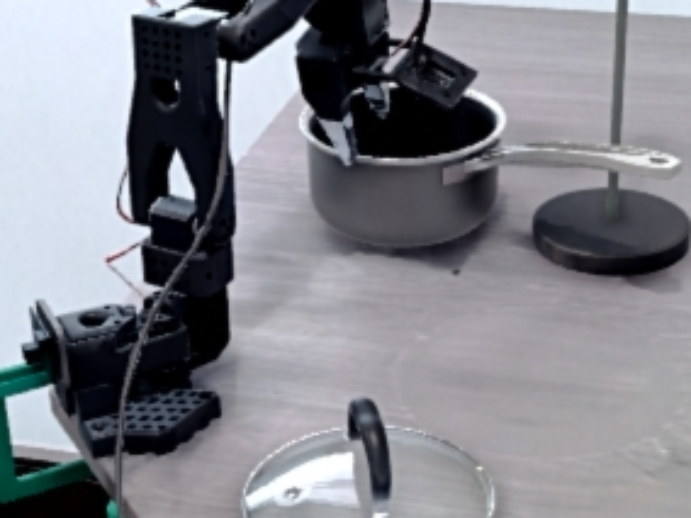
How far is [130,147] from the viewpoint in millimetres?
1009

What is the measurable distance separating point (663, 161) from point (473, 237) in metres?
0.195

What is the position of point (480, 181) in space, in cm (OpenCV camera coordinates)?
(10.0, -5.8, 121.6)

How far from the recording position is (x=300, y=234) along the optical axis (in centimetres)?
125.8

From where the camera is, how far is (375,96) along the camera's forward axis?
119.8 cm

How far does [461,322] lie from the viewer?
1.132m

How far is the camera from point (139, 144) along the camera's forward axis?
39.53 inches

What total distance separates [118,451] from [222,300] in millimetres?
214

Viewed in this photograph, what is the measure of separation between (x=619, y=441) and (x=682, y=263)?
0.240 m

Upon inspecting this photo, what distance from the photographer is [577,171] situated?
1345 millimetres

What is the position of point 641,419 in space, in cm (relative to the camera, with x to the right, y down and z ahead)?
(18.3, 9.9, 101.9)

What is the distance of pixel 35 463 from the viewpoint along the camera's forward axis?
6.713ft

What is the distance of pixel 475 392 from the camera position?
3.450 ft

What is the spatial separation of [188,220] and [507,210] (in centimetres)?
35.8

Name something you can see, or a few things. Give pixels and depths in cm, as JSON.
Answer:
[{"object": "glass lid", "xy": [302, 509], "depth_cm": 91.5}]
